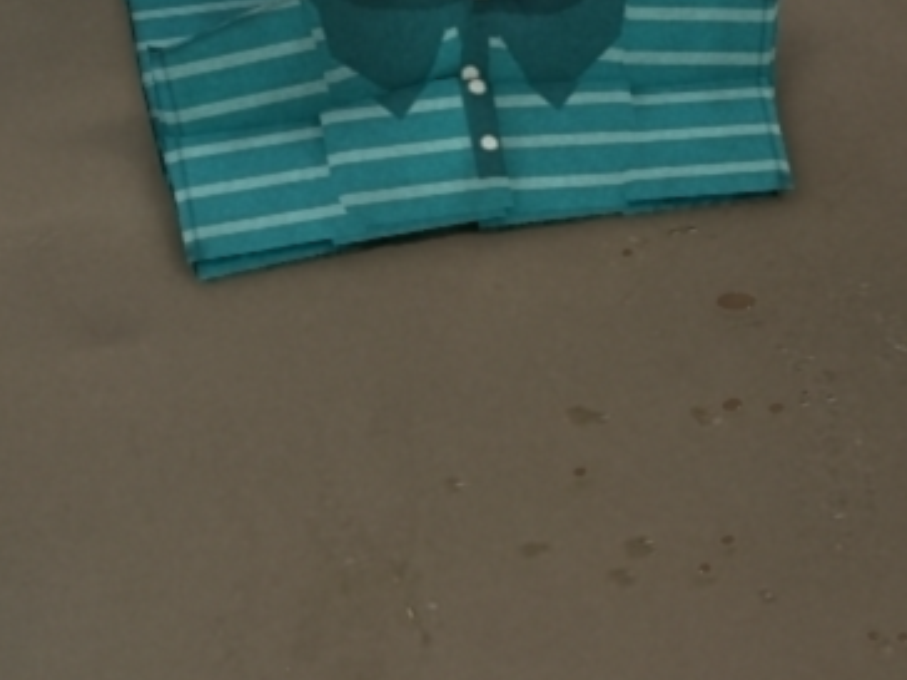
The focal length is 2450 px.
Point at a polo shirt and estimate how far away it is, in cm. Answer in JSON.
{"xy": [350, 103], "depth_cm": 130.8}
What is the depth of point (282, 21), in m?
1.279
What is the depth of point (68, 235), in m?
1.270
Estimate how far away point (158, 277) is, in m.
1.254
